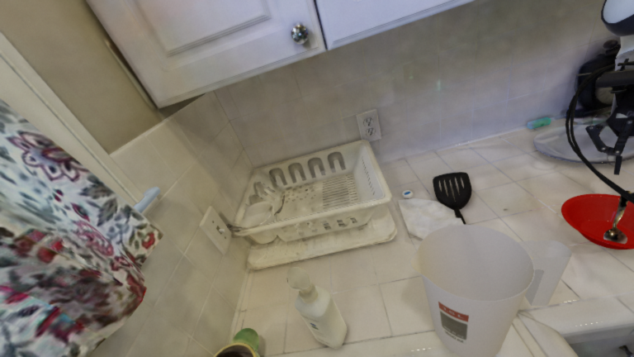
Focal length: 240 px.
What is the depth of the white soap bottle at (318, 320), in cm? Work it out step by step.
Physical span ≈ 6.7 cm
Edges: (308, 327), (337, 308)
Span in the image = √((337 − 308)² + (327 − 308)²) = 35 px
Distance = focal length × physical span / span in the image = 240 × 6.7 / 35 = 45.9 cm
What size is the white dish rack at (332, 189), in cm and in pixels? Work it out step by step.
Physical span ≈ 44.9 cm
Edges: (234, 219), (384, 178)
Span in the image = √((384 − 234)² + (219 − 178)²) = 156 px
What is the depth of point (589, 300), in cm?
41.4
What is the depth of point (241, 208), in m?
0.738
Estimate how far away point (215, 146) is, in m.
0.701
